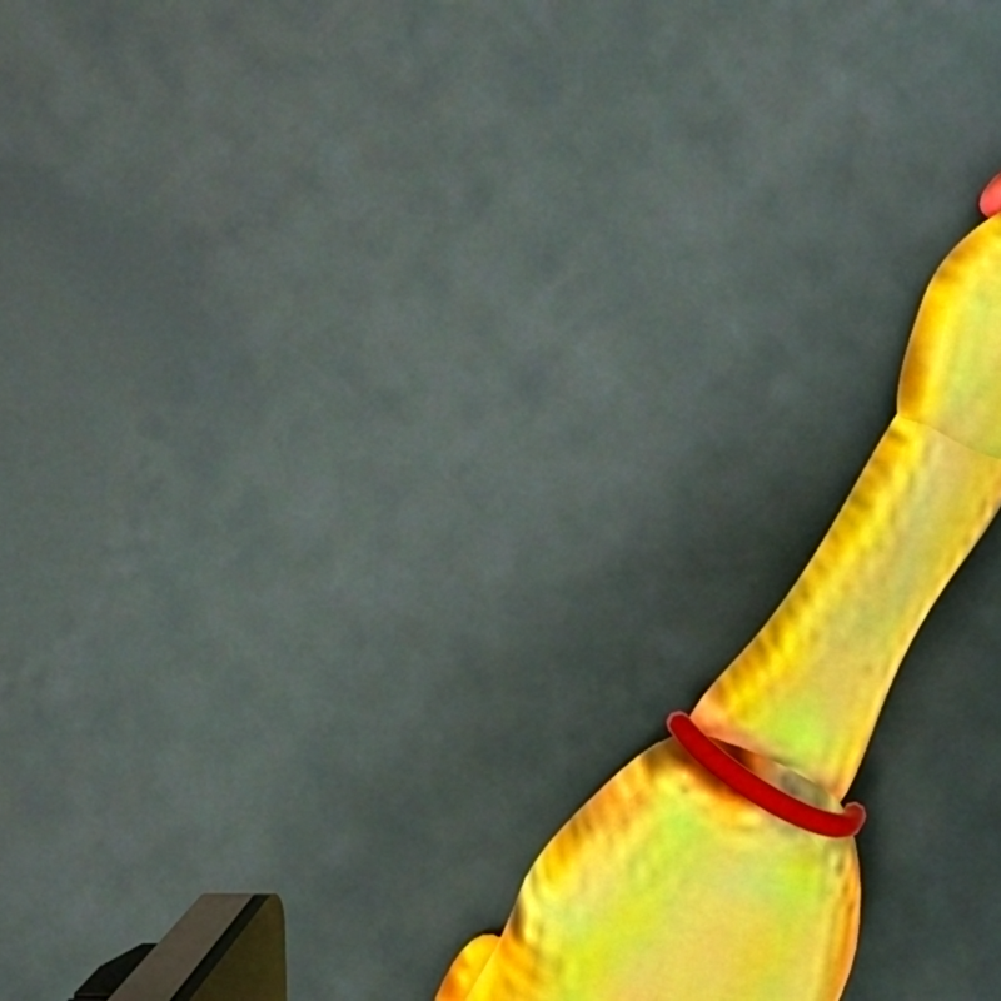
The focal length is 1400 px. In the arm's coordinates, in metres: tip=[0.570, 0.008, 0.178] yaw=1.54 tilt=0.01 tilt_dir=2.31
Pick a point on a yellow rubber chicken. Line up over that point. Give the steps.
Yellow rubber chicken: pixel (636, 876)
Where the gripper would land: (700, 620)
Gap right in the image ≈ -0.013 m
Gap up in the image ≈ -0.041 m
Image right, in the arm's axes = (cos(yaw), sin(yaw)) = (cos(1.54), sin(1.54)) = (0.031, 1.000)
Image up, in the arm's axes = (-sin(yaw), cos(yaw)) = (-1.000, 0.031)
Move = gap right × image right + gap up × image up = -0.013 × (0.031, 1.000) + (-0.041) × (-1.000, 0.031) = (0.041, -0.014) m
Target = tip + move = (0.570, 0.008) + (0.041, -0.014) = (0.611, -0.006) m
Length of the move = √(0.041² + (-0.014)²) = 0.043 m
Lined up before the move (within 0.02 m)? 0.043 ≥ 0.02, so no
